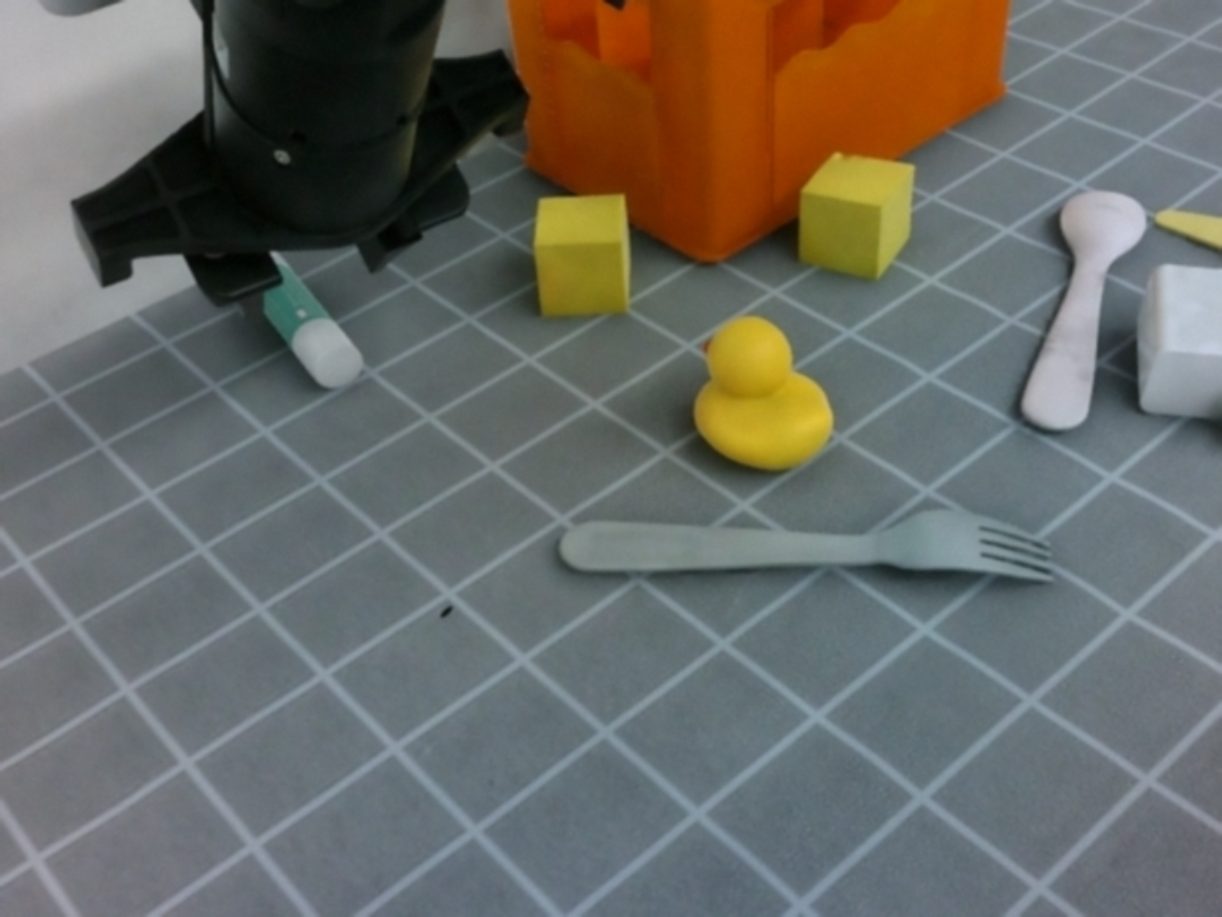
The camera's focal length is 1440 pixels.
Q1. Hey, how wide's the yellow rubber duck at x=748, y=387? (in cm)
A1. 4.0

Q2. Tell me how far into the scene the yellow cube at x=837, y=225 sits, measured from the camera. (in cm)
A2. 56.5

